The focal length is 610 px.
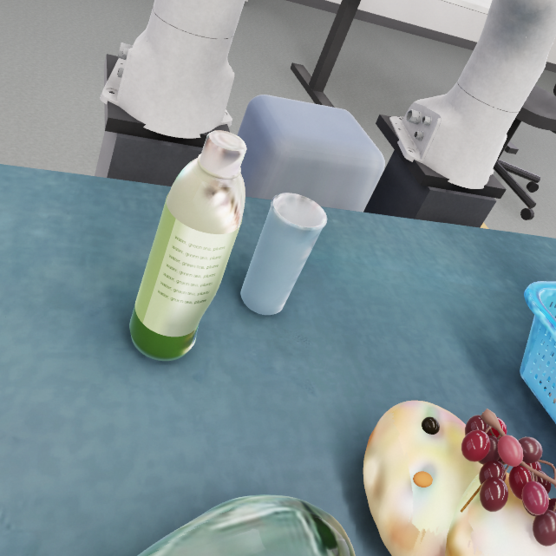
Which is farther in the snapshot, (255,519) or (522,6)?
(522,6)

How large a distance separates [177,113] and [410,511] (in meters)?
0.544

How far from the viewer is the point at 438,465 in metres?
0.459

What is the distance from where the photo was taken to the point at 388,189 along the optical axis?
1.085 metres

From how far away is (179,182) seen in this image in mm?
439

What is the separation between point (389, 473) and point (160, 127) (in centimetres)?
51.7

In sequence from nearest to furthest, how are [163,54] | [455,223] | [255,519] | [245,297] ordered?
[255,519] < [245,297] < [163,54] < [455,223]

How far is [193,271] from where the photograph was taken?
1.526 ft

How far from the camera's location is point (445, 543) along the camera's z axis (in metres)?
0.448

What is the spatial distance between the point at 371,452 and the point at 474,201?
64.4 cm

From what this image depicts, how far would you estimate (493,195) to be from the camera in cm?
102.9

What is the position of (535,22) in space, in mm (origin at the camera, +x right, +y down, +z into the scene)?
(361, -356, 791)

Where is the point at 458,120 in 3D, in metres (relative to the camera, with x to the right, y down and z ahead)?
(0.290, -0.255, 0.940)

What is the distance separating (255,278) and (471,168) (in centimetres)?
53.7

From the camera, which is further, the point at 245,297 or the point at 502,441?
the point at 245,297

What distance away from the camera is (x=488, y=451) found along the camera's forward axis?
1.447ft

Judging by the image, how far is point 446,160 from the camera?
0.970 m
